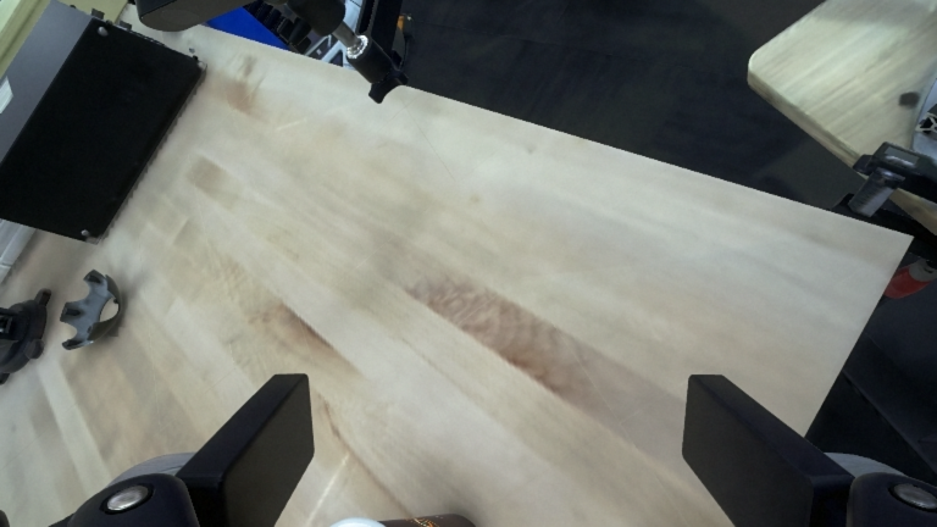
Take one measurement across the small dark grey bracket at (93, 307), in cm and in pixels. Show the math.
True span ≈ 11.3 cm
Edges: (64, 348), (113, 280)
Span in the image = √((113 - 64)² + (348 - 280)²) = 84 px
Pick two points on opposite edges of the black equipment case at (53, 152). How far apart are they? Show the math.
True span ≈ 32.6 cm
Edges: (11, 221), (131, 27)
Span in the image = √((131 - 11)² + (221 - 27)²) = 228 px
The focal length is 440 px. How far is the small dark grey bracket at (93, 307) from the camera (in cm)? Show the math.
Distance = focal length · true span / span in the image = 440 · 11.3 / 84 = 59.2 cm
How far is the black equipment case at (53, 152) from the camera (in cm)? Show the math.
Distance = focal length · true span / span in the image = 440 · 32.6 / 228 = 62.9 cm
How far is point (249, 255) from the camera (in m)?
0.537
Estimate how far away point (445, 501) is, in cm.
33.8
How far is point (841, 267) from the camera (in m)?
0.271
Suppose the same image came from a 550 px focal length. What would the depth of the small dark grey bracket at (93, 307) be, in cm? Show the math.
Distance = focal length · true span / span in the image = 550 · 11.3 / 84 = 74.0 cm
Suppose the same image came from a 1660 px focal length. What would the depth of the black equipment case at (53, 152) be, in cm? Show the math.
Distance = focal length · true span / span in the image = 1660 · 32.6 / 228 = 237.4 cm
